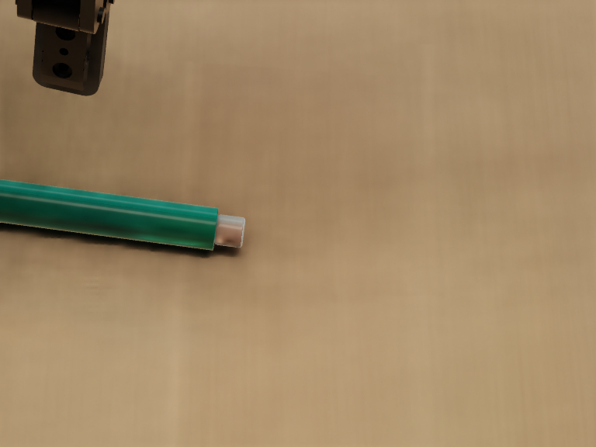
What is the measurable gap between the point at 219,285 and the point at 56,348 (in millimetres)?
67

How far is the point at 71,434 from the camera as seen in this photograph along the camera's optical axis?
794 millimetres

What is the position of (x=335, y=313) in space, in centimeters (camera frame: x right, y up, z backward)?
(1.4, -3.3, -84.1)

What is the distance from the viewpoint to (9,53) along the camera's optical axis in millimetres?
913

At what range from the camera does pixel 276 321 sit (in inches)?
32.92

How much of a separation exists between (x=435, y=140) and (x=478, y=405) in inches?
5.10

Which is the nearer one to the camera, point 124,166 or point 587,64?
point 124,166

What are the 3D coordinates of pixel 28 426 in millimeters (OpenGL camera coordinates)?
(-94, -70, -794)

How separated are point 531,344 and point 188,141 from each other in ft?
0.517

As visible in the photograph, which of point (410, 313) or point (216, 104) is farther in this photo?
point (216, 104)

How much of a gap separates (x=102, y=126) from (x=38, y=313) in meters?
0.096

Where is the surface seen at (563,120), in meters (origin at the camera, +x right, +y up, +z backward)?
(0.107, 0.041, -0.919)

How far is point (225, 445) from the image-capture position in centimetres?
79.7

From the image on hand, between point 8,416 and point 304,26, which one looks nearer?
point 8,416

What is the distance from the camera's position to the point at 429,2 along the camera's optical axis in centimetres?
95.7

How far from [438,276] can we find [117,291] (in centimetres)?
12.0

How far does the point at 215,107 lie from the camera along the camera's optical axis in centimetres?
90.4

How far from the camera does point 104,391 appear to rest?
2.650ft

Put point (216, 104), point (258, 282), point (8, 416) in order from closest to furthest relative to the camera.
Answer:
1. point (8, 416)
2. point (258, 282)
3. point (216, 104)

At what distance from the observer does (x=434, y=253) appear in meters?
0.866

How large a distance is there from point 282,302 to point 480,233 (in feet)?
0.282

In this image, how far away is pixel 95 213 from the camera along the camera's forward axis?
842mm

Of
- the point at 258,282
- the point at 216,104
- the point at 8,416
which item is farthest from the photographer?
the point at 216,104
